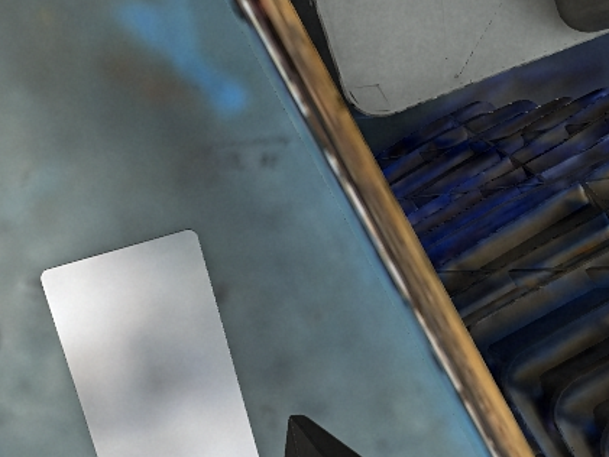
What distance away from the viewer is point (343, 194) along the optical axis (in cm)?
19.3

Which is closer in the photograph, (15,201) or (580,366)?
(15,201)

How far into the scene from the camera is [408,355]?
0.683ft

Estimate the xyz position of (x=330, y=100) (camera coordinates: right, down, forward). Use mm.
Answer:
(6, -39, 187)

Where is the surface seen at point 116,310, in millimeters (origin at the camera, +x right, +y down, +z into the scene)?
(-59, 26, 177)

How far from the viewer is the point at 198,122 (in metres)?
0.177

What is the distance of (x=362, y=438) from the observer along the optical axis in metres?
0.208

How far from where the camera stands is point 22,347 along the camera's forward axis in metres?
0.171

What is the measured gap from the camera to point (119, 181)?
0.172 m

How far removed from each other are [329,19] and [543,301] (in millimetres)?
432

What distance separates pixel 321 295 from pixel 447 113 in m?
0.928

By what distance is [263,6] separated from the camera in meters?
0.177

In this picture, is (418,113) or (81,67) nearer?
(81,67)

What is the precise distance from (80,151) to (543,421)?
361 millimetres

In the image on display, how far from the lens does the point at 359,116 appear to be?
2.662ft

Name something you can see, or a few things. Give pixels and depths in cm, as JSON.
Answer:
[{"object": "flat rectangular sheet", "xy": [142, 340], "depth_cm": 18.1}]

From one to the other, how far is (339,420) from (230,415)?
36mm
